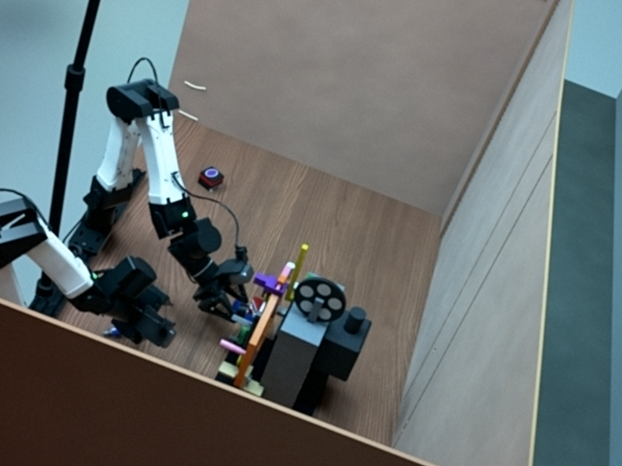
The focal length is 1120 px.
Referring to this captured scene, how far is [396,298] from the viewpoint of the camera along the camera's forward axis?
104.62 inches

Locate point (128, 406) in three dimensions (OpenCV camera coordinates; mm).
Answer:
(-208, 199, 1272)

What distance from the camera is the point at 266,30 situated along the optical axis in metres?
2.742

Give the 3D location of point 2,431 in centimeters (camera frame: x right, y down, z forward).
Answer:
(-37.6, 24.1, 135.1)

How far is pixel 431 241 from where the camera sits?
2862 millimetres

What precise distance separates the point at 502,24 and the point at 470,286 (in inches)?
31.11

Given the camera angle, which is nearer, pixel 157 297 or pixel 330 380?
pixel 157 297

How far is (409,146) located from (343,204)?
8.80 inches

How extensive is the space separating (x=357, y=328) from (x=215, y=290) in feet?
0.977

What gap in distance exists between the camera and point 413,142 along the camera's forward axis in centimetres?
283.8

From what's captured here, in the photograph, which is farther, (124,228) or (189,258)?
(124,228)

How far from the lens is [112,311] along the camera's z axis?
2099 millimetres

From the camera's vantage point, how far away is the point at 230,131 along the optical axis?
294.0 cm

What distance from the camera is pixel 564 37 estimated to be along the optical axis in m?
2.153

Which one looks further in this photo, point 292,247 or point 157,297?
point 292,247

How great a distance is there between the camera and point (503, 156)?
7.665ft

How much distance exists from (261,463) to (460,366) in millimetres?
683

